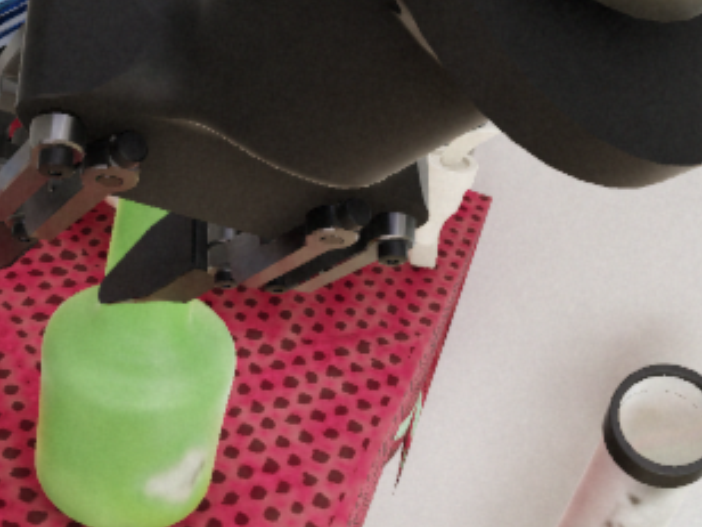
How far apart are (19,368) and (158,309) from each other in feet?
0.505

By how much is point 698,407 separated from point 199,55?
727 millimetres

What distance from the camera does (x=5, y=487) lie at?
1.381 ft

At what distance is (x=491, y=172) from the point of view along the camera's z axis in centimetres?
84.6

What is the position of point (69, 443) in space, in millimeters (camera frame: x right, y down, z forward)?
(-116, 74, 389)

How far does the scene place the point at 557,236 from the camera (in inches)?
33.78

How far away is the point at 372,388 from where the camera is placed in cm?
54.7

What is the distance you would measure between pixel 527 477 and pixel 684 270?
0.260m

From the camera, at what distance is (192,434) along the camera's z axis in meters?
0.394

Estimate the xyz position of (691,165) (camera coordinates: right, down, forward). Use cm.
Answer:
(4.0, -1.1, 12.8)

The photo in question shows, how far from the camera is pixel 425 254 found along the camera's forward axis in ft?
2.158

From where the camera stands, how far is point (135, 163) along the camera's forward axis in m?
0.176

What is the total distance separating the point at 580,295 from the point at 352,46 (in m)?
0.760

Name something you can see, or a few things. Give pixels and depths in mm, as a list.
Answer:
- green spray bottle [121,386]: 371 mm

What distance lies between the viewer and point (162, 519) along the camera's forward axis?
414mm
